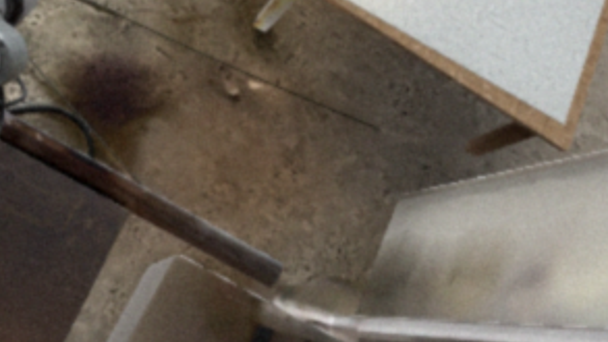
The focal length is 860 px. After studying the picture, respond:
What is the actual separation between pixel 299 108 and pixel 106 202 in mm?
1017

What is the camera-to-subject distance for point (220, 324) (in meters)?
1.584

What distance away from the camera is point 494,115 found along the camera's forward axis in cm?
221.9

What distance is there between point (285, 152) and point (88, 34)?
51.7cm

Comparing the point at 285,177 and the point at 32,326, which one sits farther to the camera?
the point at 285,177

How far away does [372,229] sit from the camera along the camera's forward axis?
201.3 cm

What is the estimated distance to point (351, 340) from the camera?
1932mm

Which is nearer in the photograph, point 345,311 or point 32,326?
point 32,326

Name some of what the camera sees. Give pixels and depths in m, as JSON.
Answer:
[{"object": "round metal bar", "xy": [189, 224], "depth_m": 1.073}]

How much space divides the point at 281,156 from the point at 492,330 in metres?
0.705

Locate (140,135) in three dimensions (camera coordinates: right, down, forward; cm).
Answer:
(-35.5, -7.6, 183.8)

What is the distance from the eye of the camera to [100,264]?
1.017m

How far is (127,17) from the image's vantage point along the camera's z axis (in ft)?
6.198

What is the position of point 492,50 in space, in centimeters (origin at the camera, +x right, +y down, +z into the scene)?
(38.6, -25.2, 185.6)

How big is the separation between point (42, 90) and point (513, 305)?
1.012 metres

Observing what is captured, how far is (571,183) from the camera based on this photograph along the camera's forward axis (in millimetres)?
1499

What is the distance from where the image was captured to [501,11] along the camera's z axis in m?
1.885
